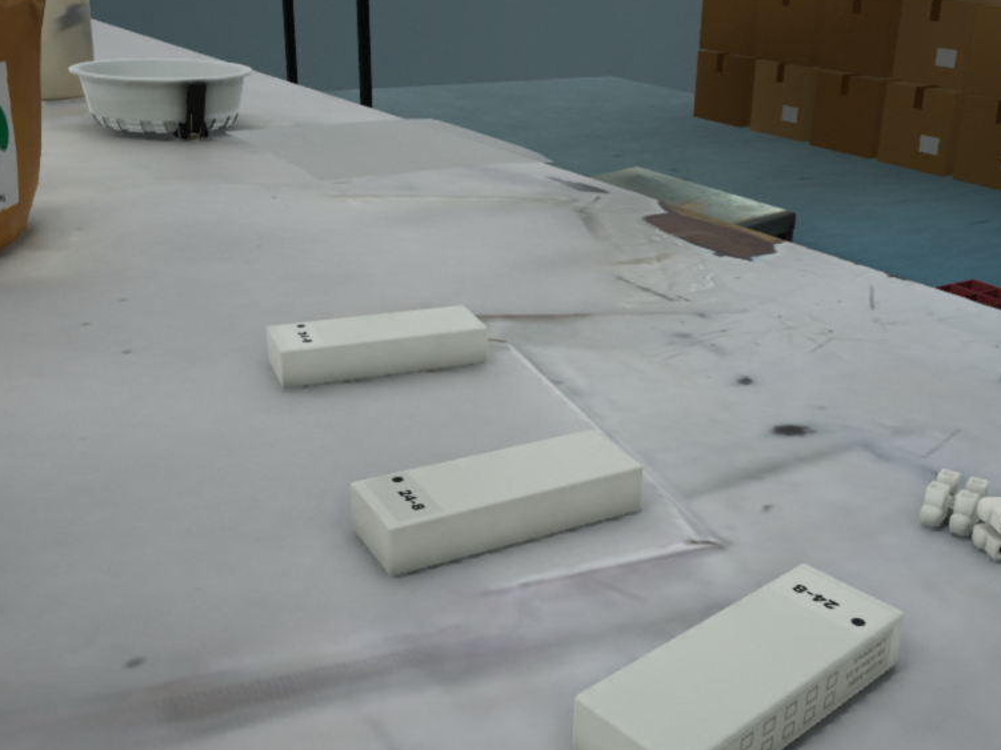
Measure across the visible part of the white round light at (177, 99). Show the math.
Physical size ≈ 13.5 cm
Opposite edges: (86, 99), (240, 99)
Size in pixels = 240 − 86 = 154 px
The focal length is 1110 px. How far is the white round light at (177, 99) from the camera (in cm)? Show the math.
Depth = focal length × physical size ÷ size in pixels = 1110 × 13.5 ÷ 154 = 97.3 cm
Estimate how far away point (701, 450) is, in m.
0.45
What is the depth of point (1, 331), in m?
0.55
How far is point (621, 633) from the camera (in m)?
0.33
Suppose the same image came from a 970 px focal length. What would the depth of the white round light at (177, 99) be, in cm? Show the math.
Depth = focal length × physical size ÷ size in pixels = 970 × 13.5 ÷ 154 = 85.0 cm
